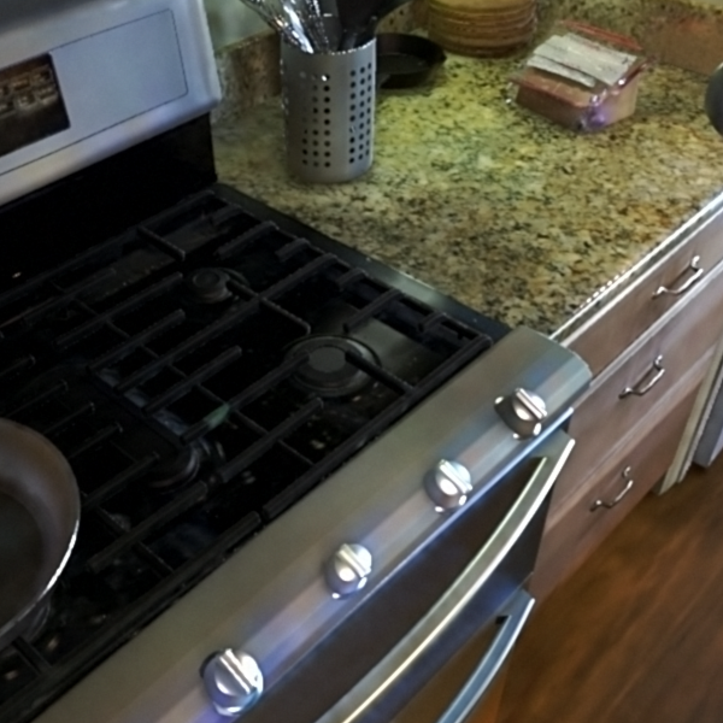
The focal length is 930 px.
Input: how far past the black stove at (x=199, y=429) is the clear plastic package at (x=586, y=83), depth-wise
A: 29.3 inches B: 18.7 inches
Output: B: 18.7 inches
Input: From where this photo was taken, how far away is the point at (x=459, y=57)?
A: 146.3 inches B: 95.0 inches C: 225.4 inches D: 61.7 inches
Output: D: 61.7 inches
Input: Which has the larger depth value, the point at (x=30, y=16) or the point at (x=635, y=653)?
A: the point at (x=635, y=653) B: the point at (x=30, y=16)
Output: A: the point at (x=635, y=653)
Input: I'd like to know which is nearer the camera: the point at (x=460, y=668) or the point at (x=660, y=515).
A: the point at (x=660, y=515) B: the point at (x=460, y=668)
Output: B: the point at (x=460, y=668)
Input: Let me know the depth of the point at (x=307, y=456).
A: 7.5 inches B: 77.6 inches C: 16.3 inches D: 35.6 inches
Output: D: 35.6 inches
